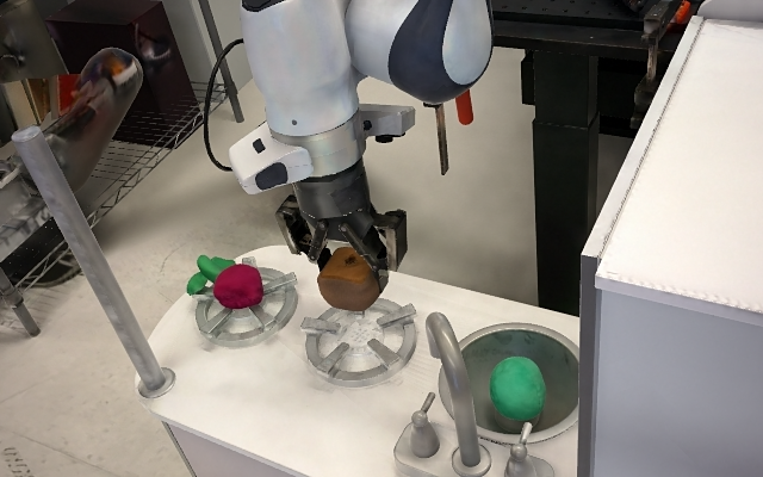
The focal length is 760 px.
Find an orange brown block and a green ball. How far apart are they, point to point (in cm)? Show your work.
Orange brown block: pixel (340, 273), depth ≈ 81.2 cm
Green ball: pixel (508, 377), depth ≈ 82.6 cm
Difference across the image ≈ 21.6 cm
Depth difference = 82.6 − 81.2 = 1.4 cm
Total distance = √(difference across the image² + depth difference²) = √(21.6² + 1.4²) = 21.6 cm
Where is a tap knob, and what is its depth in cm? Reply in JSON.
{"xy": [514, 465], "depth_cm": 68.6}
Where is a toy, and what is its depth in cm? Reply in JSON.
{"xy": [244, 293], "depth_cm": 91.9}
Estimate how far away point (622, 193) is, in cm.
43.5
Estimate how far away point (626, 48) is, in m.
0.822
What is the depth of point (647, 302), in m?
0.417
